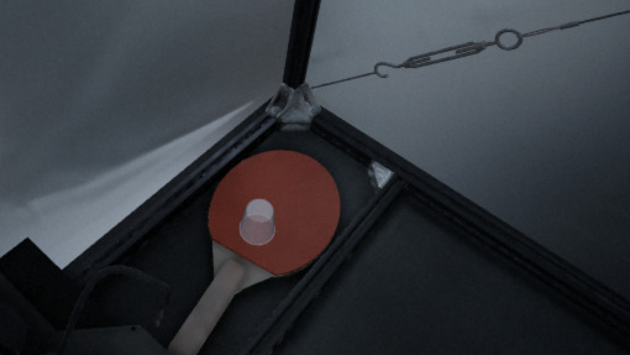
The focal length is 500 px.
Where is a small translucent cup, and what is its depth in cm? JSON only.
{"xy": [262, 220], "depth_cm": 48.2}
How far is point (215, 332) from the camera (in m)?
0.468
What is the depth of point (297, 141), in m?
0.622
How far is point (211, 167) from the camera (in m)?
0.568
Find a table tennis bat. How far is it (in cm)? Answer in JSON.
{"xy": [284, 172], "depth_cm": 56.7}
